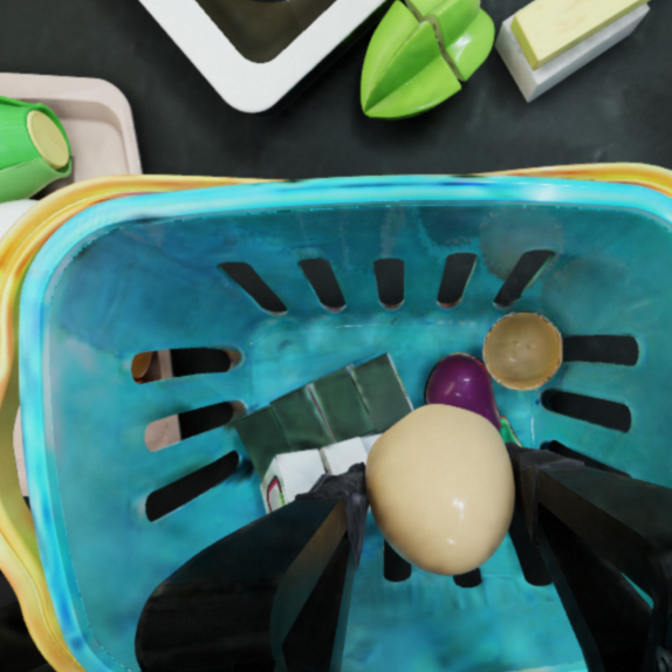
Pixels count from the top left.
> The green toy food near (x=403, y=90) closer than pixel (x=111, y=123)?
yep
> Pixel (x=265, y=218) closer than pixel (x=262, y=94)?
yep
> Pixel (x=155, y=481) closer than pixel (x=49, y=498)?
nope
